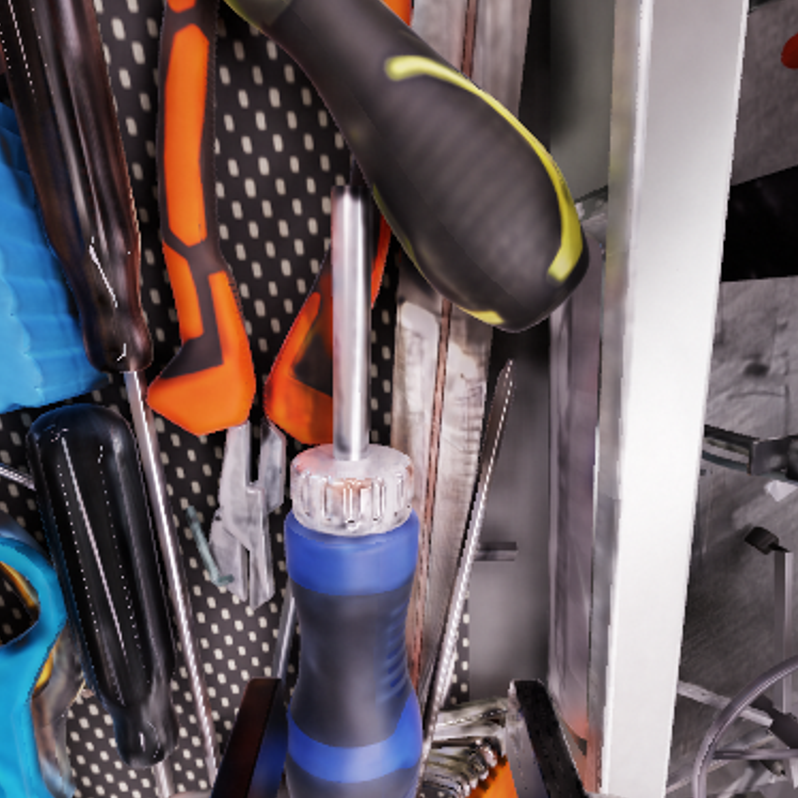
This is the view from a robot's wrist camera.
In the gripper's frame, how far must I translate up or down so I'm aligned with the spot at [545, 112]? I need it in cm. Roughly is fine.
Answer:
up 13 cm
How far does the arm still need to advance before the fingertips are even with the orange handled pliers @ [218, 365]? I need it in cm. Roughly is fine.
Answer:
3 cm
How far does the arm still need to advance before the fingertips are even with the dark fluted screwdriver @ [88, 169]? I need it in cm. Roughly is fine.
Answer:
3 cm
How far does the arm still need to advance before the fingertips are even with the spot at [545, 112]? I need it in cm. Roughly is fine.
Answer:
6 cm
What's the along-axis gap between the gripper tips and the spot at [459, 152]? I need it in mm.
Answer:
14 mm
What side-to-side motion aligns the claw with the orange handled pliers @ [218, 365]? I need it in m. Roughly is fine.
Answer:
left 0.04 m
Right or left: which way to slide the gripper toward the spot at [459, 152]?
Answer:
right
